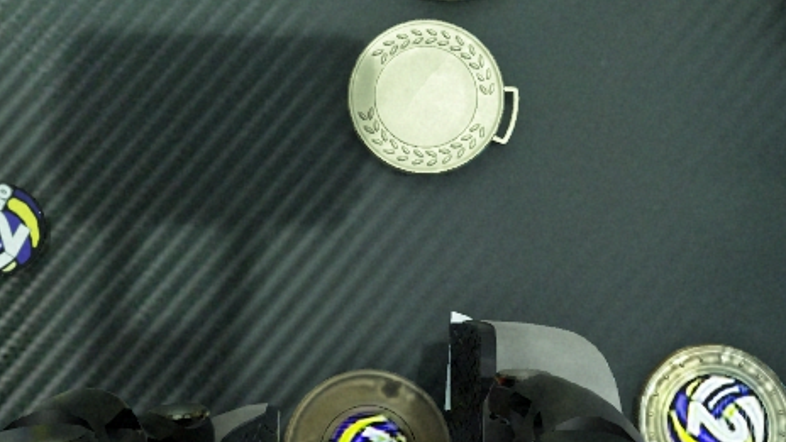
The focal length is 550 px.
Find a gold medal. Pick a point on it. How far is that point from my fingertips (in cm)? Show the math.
Where the fingertips would meet: pixel (368, 440), depth ≈ 12.5 cm
Gold medal: pixel (429, 87), depth ≈ 13.1 cm
Forward = object depth - fingertip depth = 13.1 - 12.5 = 0.6 cm
Right of the fingertips ≈ 1.4 cm
Down from the fingertips ≈ -8.2 cm
Distance = √(forward² + right² + down²) = √(0.6² + 1.4² + (-8.2)²) = 8.3 cm
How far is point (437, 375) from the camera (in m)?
0.13
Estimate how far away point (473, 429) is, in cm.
9.8
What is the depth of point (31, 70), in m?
0.13
